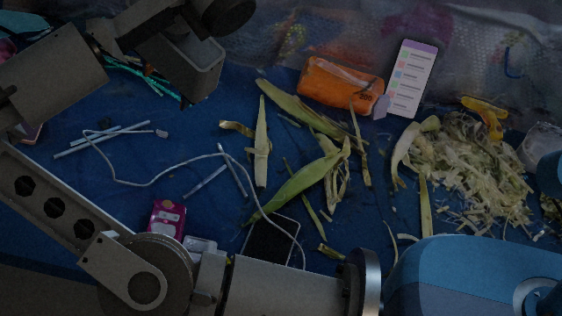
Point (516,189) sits 5.2ft from the camera.
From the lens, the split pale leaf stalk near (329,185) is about 4.8ft away.
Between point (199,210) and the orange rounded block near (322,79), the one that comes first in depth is point (199,210).
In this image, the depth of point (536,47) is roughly 5.1ft.
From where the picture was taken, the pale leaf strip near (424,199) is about 4.9ft away.
